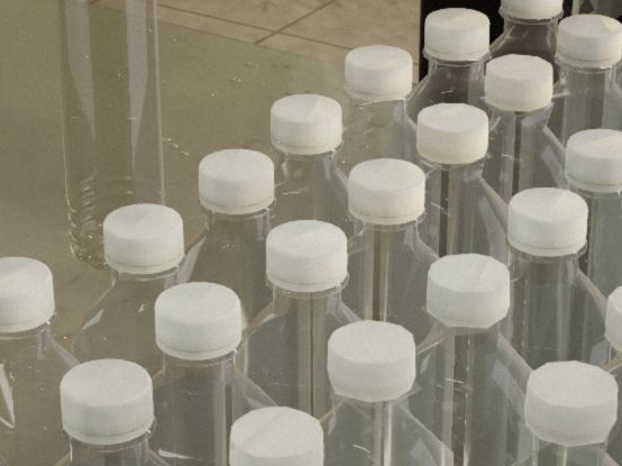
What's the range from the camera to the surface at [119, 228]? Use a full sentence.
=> In this image, the depth of the surface at [119, 228] is roughly 74.8 cm.
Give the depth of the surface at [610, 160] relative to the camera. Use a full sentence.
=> In this image, the depth of the surface at [610, 160] is roughly 80.0 cm.
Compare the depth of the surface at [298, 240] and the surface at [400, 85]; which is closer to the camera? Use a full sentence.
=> Depth-wise, of the surface at [298, 240] and the surface at [400, 85], the nearer is the surface at [298, 240].
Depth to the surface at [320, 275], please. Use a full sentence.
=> The surface at [320, 275] lies at roughly 73.3 cm from the camera.
